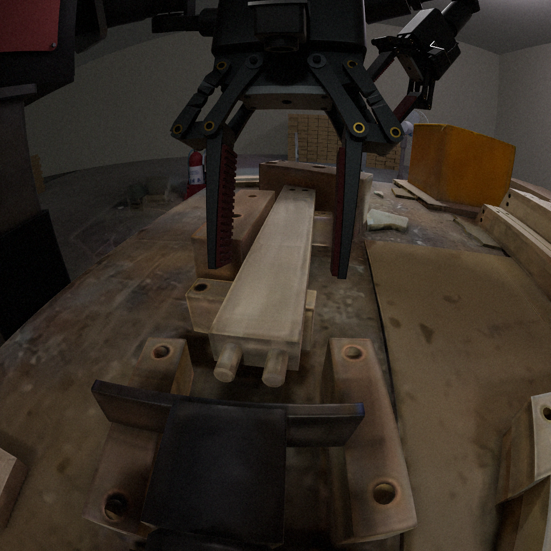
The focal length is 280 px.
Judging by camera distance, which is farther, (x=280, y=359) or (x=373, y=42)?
(x=373, y=42)

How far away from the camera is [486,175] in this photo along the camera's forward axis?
47.2cm

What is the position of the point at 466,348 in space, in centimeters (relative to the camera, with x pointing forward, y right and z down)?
(17.7, 14.6, 5.6)

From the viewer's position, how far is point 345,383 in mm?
126

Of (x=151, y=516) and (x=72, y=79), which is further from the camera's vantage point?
(x=72, y=79)

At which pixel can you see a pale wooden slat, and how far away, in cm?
(246, 319), 13.6 cm

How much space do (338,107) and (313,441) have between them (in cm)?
15.4

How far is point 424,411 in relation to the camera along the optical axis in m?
0.137

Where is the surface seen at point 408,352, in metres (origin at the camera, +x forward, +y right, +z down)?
(0.179, 0.094, 0.054)

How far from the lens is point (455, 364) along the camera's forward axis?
16.5 centimetres

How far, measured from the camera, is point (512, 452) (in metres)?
0.084

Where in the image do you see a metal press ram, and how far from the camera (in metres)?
[223, 505], 0.055 metres

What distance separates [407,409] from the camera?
14.0 cm

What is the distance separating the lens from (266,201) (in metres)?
0.272

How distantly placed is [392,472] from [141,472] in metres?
0.099

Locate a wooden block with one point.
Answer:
(375, 509)

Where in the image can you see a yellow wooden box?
(465, 172)

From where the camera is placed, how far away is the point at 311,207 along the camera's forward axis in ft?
0.930

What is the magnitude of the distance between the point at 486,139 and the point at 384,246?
425mm

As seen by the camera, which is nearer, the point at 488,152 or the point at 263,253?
the point at 263,253

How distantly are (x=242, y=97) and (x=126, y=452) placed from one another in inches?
7.41
